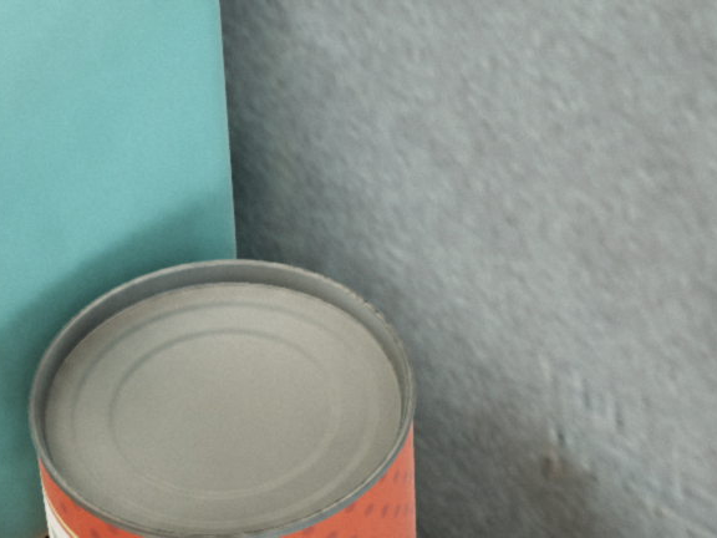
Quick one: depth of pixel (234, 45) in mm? 573
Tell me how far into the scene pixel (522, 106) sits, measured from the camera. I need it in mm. 514
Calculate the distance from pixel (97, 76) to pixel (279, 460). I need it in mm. 68
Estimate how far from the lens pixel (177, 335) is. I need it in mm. 542
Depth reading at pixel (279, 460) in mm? 521
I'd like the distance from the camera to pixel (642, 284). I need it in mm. 514
